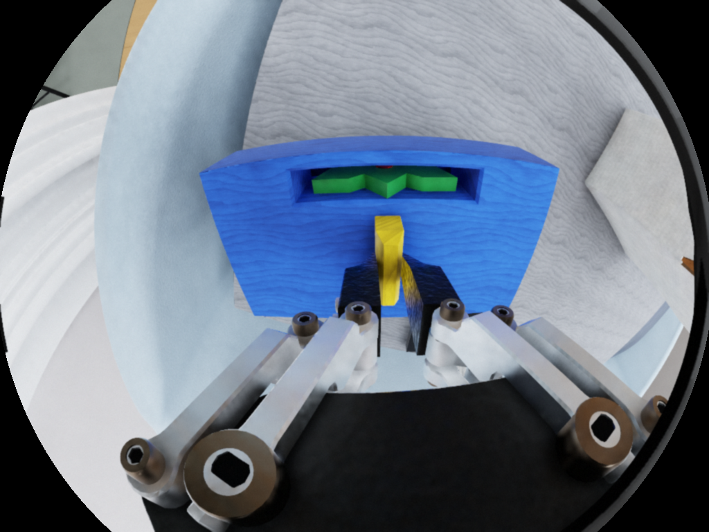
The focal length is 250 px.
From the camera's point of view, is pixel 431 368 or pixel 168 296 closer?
pixel 431 368

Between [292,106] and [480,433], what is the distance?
8.43 inches

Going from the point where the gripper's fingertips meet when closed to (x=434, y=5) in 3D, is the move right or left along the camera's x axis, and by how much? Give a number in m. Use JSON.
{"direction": "right", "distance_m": 0.043}

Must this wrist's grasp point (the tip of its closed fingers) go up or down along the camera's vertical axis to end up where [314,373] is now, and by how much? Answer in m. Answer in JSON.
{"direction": "down", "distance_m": 0.022}

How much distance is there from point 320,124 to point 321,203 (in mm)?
104

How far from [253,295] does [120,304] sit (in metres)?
0.152

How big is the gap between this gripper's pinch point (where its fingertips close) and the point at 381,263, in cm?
2.0

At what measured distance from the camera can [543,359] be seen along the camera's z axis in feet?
0.109

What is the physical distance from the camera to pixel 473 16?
0.104 meters

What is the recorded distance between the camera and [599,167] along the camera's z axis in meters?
0.153

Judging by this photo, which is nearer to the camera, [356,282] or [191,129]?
[356,282]

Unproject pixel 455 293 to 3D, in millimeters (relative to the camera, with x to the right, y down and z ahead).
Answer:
(31, 8, 72)

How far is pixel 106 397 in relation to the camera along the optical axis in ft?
1.034

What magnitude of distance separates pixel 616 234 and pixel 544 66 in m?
0.248

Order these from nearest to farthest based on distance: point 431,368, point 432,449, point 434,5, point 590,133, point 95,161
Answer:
point 432,449, point 431,368, point 434,5, point 590,133, point 95,161

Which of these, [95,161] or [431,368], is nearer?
[431,368]

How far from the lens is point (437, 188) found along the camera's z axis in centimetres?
11.2

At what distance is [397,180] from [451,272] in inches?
2.40

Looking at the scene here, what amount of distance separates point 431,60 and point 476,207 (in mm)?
129

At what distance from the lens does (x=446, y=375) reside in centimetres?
6.2

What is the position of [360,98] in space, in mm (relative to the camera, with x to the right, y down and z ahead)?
(4, -128, 159)

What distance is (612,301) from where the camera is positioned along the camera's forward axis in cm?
28.3

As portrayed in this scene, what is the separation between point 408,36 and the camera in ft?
0.407

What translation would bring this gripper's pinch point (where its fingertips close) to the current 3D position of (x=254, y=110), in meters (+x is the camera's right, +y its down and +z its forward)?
(-0.099, -0.122, 0.037)

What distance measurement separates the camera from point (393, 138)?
0.120 metres

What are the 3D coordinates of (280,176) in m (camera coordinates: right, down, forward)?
(-0.033, -0.040, 0.103)

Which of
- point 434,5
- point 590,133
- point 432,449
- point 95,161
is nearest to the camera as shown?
point 432,449
